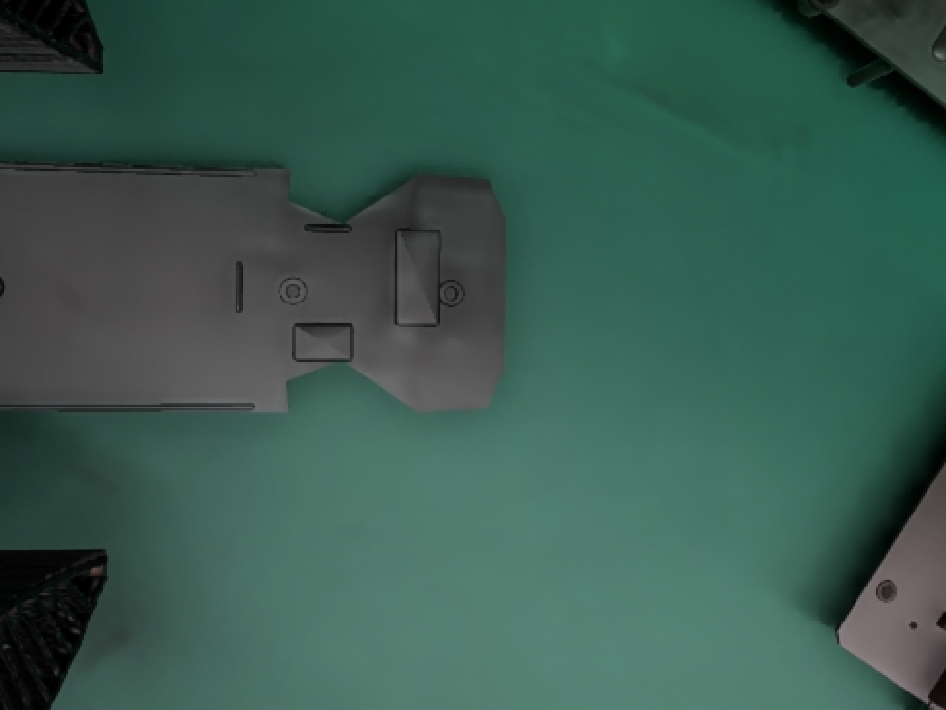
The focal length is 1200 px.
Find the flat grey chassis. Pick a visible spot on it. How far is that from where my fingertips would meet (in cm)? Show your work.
Where the fingertips would meet: at (46, 311), depth ≈ 19.0 cm
Flat grey chassis: at (20, 316), depth ≈ 21.8 cm
Ahead = object depth - fingertip depth = 21.8 - 19.0 = 2.8 cm
Right of the fingertips ≈ -1.6 cm
Down from the fingertips ≈ 0.0 cm
Straight-line distance = √(ahead² + right² + down²) = √(2.8² + (-1.6)² + 0.0²) = 3.2 cm
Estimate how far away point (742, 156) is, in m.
0.247
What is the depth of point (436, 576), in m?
0.237
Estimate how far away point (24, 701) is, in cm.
15.7
